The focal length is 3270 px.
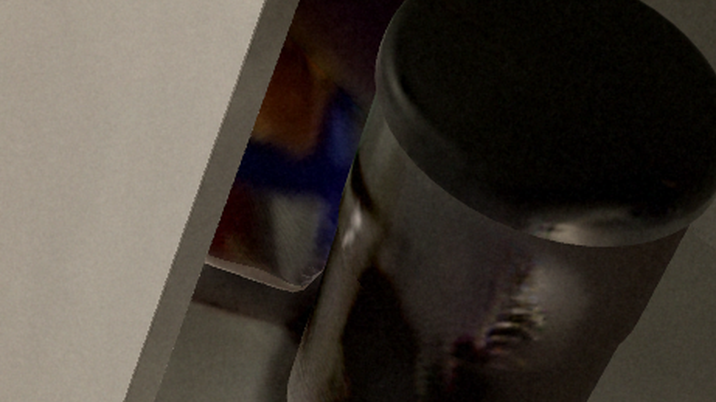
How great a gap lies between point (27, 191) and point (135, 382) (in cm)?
5.4

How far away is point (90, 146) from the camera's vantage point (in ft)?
2.502

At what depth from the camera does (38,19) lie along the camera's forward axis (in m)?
0.753

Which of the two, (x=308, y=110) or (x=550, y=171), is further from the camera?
(x=308, y=110)

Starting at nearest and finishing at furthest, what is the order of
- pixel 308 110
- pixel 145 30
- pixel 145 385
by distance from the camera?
1. pixel 145 30
2. pixel 145 385
3. pixel 308 110

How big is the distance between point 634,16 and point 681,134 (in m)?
0.043

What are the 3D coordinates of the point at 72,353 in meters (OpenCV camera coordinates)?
(-0.070, 0.037, 0.804)

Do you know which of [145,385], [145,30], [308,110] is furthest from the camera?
[308,110]

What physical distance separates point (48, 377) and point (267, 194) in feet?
0.428

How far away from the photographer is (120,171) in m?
0.760

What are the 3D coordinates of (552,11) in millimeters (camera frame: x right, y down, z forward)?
(51, -49, 855)

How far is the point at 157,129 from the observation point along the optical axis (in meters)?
0.745

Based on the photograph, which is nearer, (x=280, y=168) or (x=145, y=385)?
(x=145, y=385)

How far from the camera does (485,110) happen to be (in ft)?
2.696

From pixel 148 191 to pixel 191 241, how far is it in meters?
0.016

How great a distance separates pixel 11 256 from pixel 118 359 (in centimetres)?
3.7

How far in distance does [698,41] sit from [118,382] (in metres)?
0.350

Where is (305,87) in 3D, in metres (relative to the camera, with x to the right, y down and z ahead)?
(-0.015, -0.032, 0.917)

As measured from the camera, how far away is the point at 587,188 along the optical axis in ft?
2.665

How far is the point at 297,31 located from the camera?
3.019 feet

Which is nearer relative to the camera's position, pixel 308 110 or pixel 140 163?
pixel 140 163

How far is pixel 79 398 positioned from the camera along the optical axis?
810 mm

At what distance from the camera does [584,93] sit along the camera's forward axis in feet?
2.743
